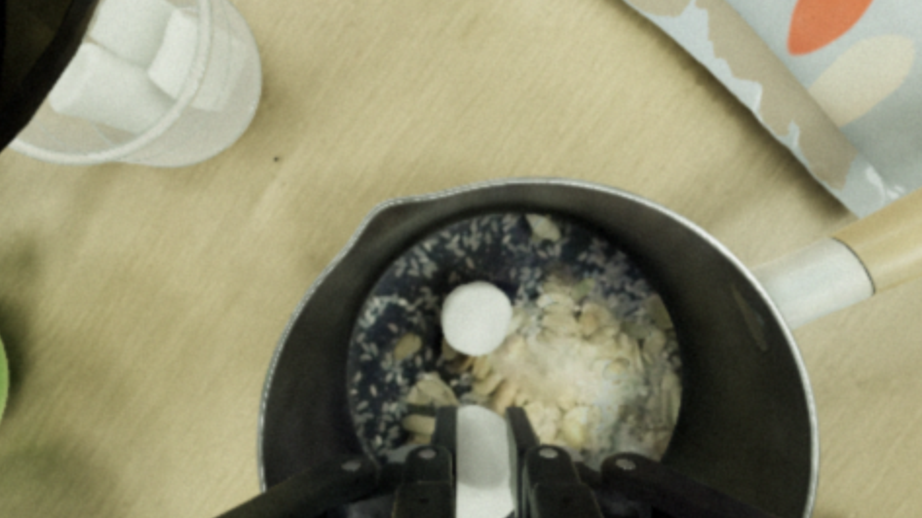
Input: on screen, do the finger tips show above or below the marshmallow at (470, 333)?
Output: The finger tips appear below the marshmallow at (470, 333) in the image.
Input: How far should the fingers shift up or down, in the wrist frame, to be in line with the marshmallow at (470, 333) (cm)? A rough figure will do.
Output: Roughly 3 centimeters up.
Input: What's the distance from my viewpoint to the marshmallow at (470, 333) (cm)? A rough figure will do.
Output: Looks like 18 centimeters.
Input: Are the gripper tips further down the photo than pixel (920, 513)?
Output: No.
